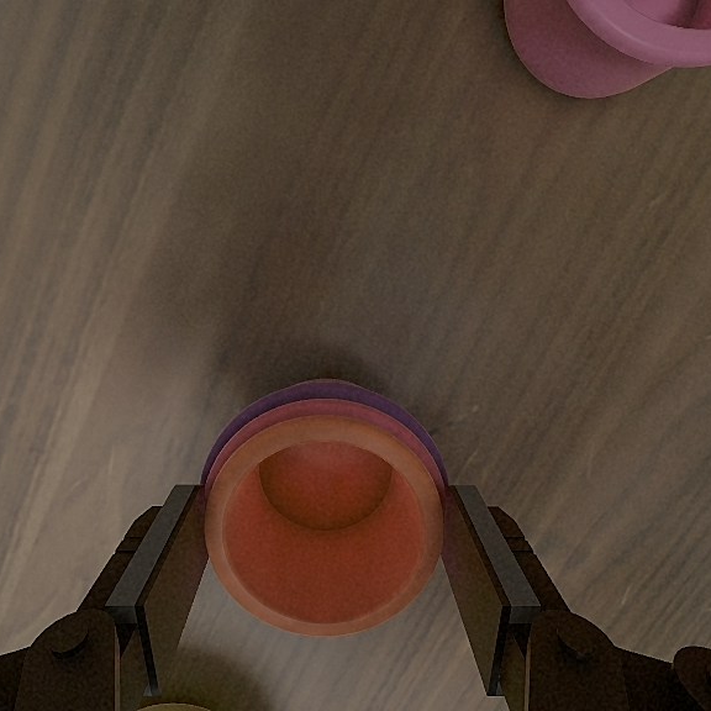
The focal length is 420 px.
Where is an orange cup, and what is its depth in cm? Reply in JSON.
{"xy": [365, 556], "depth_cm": 12.4}
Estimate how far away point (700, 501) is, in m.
0.159
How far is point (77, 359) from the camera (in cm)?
14.9
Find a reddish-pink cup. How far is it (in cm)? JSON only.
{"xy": [254, 426], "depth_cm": 10.3}
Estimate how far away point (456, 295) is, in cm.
14.5
